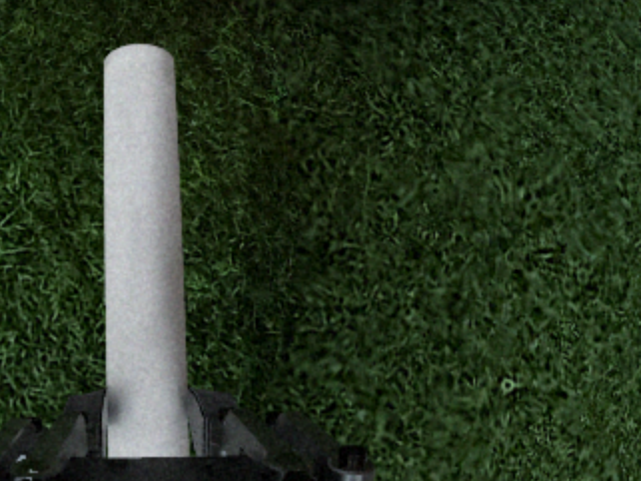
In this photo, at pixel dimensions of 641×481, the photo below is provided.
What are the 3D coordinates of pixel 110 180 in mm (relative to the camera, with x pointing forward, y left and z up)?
(223, 78, 23)

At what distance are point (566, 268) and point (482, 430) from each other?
0.127 m

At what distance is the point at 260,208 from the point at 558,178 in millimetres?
221

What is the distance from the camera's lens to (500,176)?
16.33 inches

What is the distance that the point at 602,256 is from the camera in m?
0.425

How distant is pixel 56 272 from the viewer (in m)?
0.316

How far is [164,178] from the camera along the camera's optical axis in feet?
0.740

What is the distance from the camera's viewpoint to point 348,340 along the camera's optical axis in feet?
1.163

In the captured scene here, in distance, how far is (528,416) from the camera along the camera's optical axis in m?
0.377

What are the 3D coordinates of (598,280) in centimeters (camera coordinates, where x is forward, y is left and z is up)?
(41.9, -20.0, -2.4)

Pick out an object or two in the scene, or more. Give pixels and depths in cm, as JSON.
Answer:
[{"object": "white tube", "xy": [128, 100], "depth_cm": 22.8}]

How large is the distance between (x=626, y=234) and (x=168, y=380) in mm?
371

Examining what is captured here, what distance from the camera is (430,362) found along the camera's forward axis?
36.6cm

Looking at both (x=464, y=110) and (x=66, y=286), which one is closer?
(x=66, y=286)

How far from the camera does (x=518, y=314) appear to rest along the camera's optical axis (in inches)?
15.43

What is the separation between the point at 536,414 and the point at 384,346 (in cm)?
11.6
